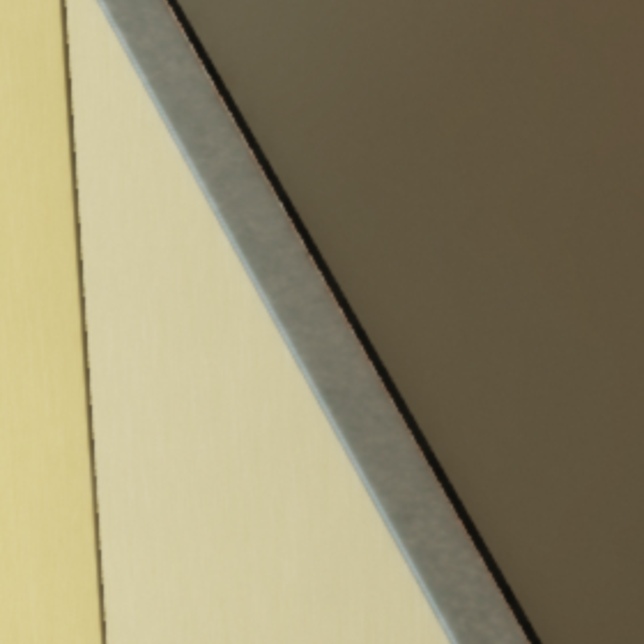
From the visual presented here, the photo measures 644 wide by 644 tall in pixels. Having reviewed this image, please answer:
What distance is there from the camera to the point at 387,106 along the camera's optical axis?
1.551m

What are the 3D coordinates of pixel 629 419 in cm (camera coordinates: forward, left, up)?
(145.3, -8.3, -2.6)

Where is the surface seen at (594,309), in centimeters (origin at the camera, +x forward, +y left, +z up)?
(148.6, -7.5, 0.3)

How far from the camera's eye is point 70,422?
5.835 feet

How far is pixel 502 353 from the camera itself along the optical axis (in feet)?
4.835

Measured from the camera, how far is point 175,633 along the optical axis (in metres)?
1.706

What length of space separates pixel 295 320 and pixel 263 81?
105mm

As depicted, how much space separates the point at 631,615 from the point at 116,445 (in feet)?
1.161

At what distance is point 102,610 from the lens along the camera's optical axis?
1811 mm

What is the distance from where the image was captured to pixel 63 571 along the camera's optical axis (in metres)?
1.853

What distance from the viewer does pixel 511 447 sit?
1.446 meters

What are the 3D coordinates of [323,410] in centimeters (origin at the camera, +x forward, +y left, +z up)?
(145.7, 0.0, -2.4)

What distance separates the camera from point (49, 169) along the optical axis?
5.610ft

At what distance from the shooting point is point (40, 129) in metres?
1.708

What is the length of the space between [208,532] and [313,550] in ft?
0.407
